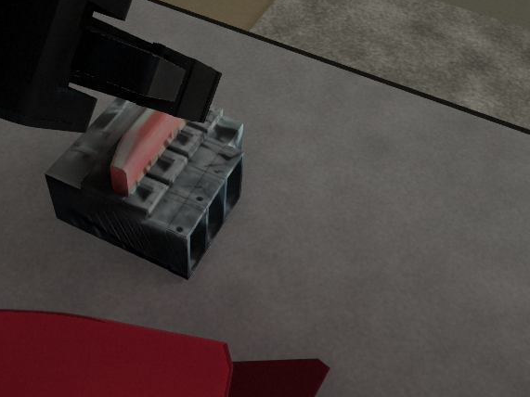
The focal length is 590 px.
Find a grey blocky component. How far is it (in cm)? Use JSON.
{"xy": [170, 208], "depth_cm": 34.6}
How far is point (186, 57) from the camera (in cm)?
24.6
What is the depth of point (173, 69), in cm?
22.2
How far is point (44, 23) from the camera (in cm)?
16.6
